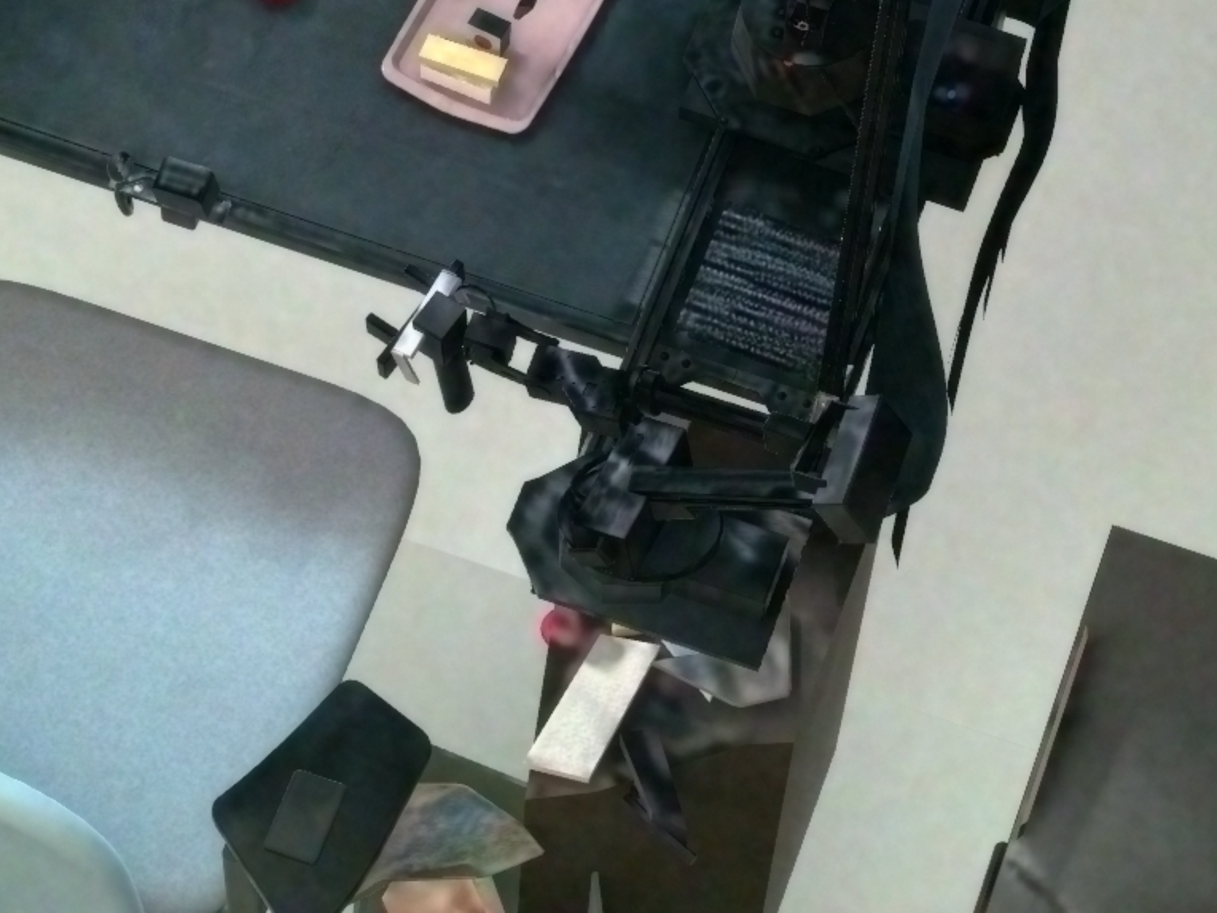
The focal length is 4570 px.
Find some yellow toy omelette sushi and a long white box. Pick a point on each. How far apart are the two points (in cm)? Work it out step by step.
Yellow toy omelette sushi: pixel (488, 77), depth: about 407.7 cm
Long white box: pixel (606, 666), depth: about 397.2 cm
Offset in the image plane: about 52.5 cm
Depth offset = 407.7 - 397.2 = 10.5 cm
Distance = sqrt(offset in the image plane^2 + depth offset^2) = sqrt(52.5^2 + 10.5^2) = 53.5 cm
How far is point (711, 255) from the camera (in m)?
4.034
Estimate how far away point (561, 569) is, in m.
3.832
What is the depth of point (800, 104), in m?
4.059
